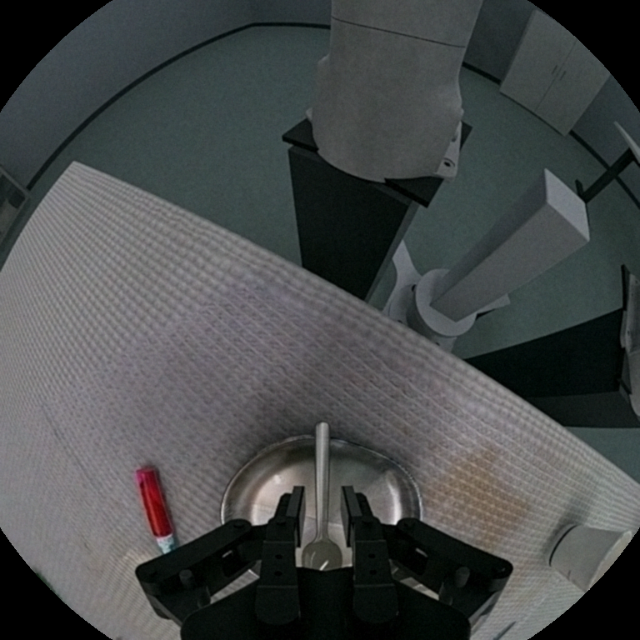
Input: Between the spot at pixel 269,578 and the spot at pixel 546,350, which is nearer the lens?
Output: the spot at pixel 269,578
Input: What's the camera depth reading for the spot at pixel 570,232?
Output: 197 millimeters
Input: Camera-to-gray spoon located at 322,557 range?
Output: 136 millimeters
